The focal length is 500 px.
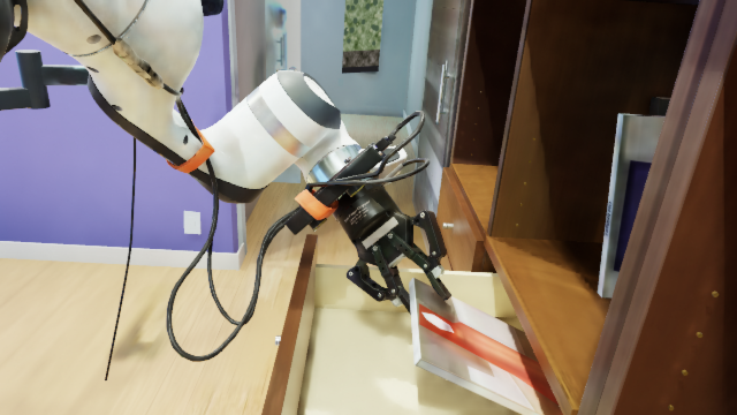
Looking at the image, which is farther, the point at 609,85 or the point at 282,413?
the point at 609,85

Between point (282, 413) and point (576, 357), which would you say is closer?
point (282, 413)

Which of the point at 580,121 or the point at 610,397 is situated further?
the point at 580,121

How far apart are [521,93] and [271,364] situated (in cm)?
169.8

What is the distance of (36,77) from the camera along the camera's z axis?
0.657 m

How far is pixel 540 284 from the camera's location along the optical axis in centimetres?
61.8

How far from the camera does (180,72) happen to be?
41.4 cm

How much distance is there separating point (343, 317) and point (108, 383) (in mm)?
1570

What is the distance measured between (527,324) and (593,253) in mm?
224

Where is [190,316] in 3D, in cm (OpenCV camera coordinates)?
(-81.3, 49.7, 229.9)

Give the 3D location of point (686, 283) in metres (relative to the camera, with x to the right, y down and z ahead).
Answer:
(0.209, 0.049, 0.330)

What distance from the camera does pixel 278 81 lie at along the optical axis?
1.862 feet

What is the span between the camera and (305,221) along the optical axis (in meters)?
0.579

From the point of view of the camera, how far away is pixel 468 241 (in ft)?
2.626

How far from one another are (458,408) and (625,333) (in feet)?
0.915

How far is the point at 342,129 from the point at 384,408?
350 mm

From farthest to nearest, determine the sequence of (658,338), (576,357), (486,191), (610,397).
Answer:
1. (486,191)
2. (576,357)
3. (610,397)
4. (658,338)

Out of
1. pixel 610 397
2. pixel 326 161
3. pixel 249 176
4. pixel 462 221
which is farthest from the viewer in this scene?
pixel 462 221

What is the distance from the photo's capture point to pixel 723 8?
11.02 inches

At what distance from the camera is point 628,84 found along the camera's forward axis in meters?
0.648

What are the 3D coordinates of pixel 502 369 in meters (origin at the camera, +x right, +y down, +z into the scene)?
(0.152, 0.183, 0.568)

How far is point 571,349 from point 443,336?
0.134 meters

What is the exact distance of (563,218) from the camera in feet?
2.369
